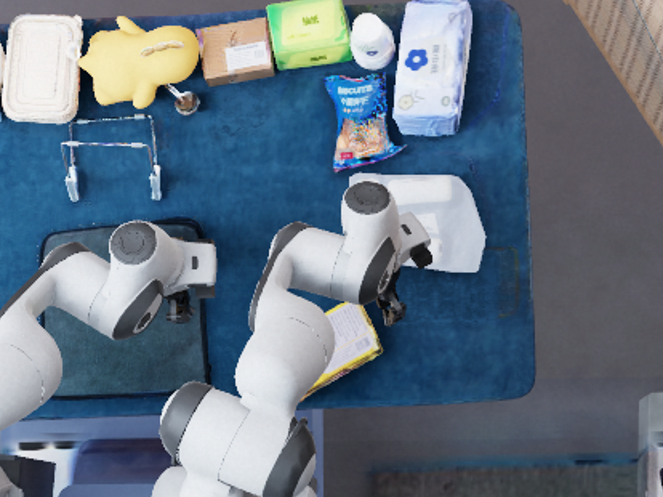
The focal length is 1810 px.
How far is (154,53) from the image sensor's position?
10.187 feet

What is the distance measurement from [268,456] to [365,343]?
0.696 meters

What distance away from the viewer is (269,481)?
239.3cm

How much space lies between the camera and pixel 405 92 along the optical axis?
3.091m

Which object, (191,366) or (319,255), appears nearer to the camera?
(319,255)

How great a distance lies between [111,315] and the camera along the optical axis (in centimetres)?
269.2

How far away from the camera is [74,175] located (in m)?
3.186

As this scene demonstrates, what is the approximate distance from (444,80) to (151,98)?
51.2cm

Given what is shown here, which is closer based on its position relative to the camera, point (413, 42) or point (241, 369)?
point (241, 369)

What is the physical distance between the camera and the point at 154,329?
3.143m

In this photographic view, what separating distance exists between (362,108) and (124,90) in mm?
414

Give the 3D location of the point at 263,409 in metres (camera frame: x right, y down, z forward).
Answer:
(-0.091, 0.215, 2.421)

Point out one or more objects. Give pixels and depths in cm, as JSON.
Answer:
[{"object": "brown cardboard box", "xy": [245, 47], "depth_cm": 315.6}, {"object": "yellow plush toy", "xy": [125, 53], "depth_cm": 312.2}, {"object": "light blue tissue pack", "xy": [433, 101], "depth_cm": 308.5}, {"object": "blue snack bag", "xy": [362, 124], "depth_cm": 313.3}, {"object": "wire rack", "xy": [72, 178], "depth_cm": 318.5}, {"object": "green tissue pack", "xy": [314, 37], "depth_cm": 314.0}]

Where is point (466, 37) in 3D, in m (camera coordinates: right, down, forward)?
(0.234, -0.364, 3.124)

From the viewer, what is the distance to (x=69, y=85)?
315.8cm

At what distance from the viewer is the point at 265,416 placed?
241.7 centimetres

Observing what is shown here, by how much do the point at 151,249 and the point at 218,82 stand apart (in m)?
0.598

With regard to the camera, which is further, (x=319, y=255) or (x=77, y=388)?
(x=77, y=388)
